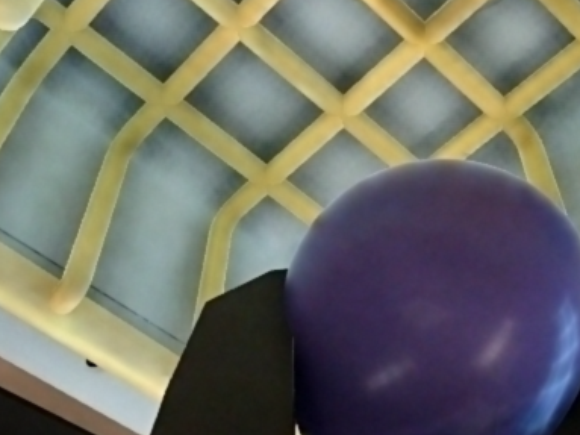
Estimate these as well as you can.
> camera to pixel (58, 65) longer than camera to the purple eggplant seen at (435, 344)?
yes
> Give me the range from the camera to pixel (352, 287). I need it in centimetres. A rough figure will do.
10 cm
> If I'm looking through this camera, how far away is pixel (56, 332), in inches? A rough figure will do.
7 in
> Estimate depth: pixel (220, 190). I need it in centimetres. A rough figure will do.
23 cm
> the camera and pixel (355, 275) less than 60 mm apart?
no
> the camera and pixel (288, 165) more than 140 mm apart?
yes
